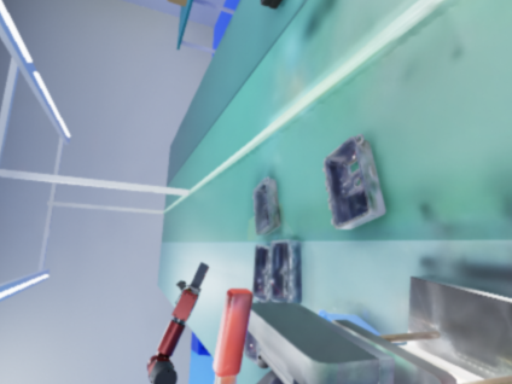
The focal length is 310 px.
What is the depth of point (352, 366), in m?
0.18
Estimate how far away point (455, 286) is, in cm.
34.8
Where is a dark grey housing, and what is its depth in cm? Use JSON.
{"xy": [355, 209], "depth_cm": 53.1}
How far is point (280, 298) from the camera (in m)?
0.72
